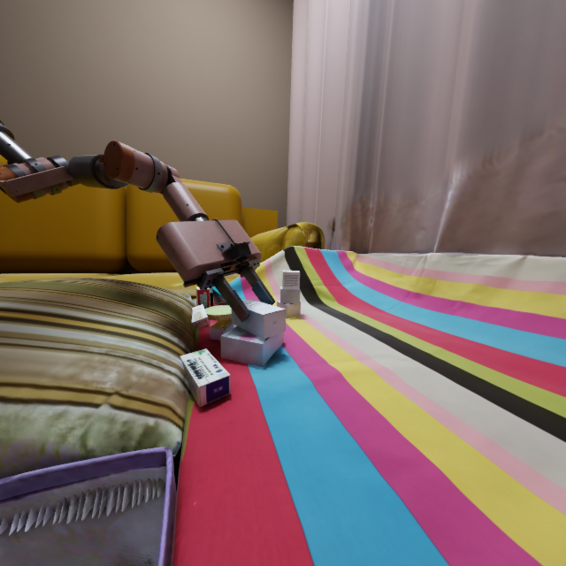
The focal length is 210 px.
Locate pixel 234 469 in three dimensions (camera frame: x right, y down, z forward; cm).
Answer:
(-3.3, 12.8, 14.2)

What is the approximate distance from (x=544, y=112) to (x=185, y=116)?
1.696m

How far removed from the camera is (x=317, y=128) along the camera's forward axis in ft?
3.883

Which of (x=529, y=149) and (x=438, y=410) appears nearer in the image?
(x=438, y=410)

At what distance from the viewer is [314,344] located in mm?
345

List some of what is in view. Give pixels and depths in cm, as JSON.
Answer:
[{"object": "white box", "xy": [258, 322], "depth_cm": 27.9}]

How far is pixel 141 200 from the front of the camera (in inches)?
40.00

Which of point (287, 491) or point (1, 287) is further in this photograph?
point (1, 287)

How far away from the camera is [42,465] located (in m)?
0.140

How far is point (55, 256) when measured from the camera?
2.945ft

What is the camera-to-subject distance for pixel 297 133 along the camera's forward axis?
4.668 feet

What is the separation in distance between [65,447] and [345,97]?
1.263 metres

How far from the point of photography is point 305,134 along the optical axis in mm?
1261

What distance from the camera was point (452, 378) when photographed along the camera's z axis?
262mm

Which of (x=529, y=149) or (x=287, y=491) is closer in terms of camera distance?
(x=287, y=491)

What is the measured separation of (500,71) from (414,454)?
2.347ft

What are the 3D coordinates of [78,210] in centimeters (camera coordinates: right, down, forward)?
(-92.1, -32.4, 92.9)

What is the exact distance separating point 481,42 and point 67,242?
58.75 inches
